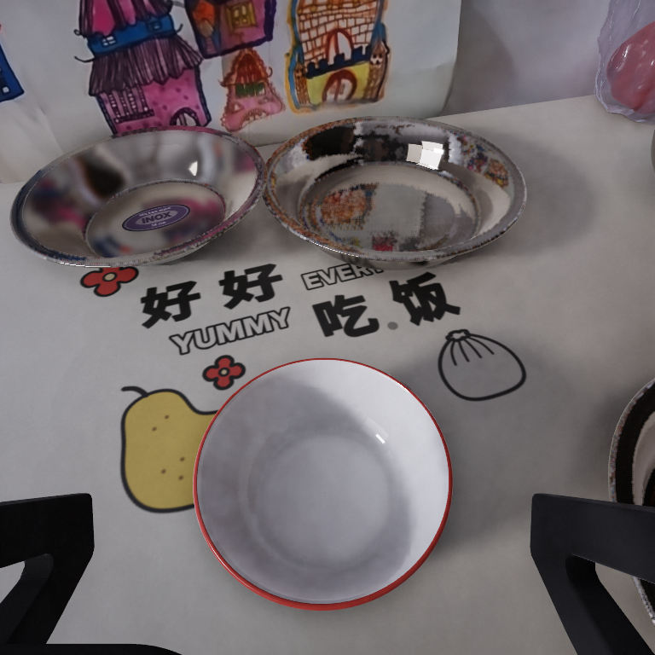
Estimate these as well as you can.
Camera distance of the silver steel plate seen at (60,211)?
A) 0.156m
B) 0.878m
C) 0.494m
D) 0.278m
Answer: D
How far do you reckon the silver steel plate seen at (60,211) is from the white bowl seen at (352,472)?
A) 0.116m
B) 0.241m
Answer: B
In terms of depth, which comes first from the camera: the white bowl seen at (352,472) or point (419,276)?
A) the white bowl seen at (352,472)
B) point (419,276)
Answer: A
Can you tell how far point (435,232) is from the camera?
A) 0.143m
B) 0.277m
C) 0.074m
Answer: B
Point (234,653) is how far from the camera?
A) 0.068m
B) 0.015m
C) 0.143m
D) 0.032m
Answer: C
